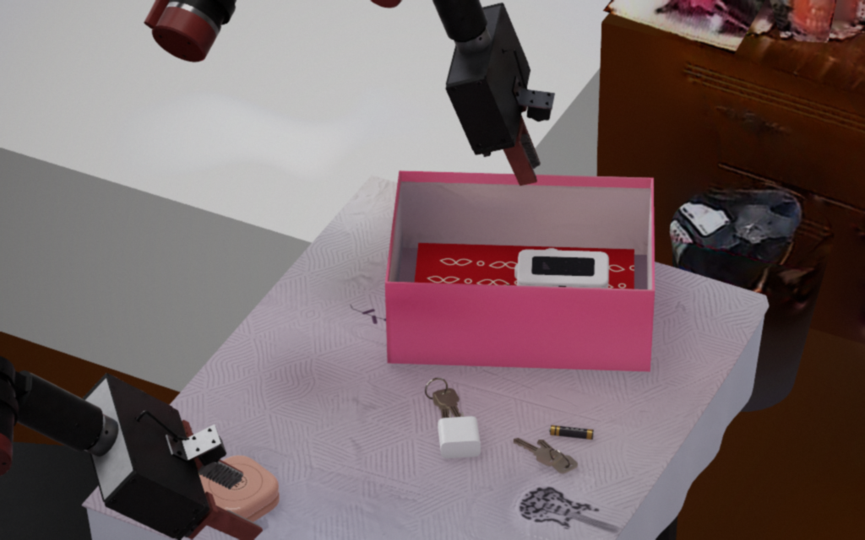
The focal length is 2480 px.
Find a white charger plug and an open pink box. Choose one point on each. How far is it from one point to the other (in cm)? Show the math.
White charger plug: pixel (459, 438), depth ≈ 246.7 cm
Open pink box: pixel (494, 211), depth ≈ 269.8 cm
Offset across the image ≈ 23.5 cm
Depth offset = 269.8 - 246.7 = 23.1 cm
Straight-line distance = sqrt(offset across the image^2 + depth offset^2) = sqrt(23.5^2 + 23.1^2) = 33.0 cm
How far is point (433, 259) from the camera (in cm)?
271.1
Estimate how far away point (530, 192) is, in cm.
267.9
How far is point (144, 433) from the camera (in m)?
2.216
